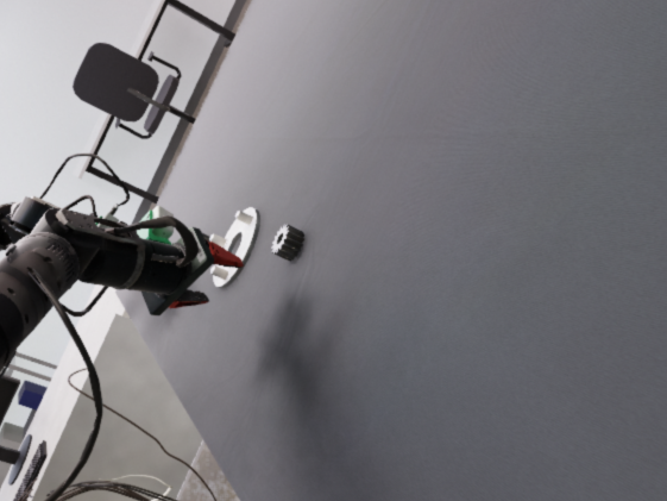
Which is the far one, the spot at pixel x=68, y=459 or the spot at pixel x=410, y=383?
the spot at pixel x=68, y=459
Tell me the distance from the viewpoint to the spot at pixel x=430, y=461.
22.0 inches
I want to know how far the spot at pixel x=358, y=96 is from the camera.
39.1 inches
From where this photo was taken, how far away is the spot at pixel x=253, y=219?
44.7 inches
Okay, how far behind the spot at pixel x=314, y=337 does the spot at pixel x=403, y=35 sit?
5.3 inches
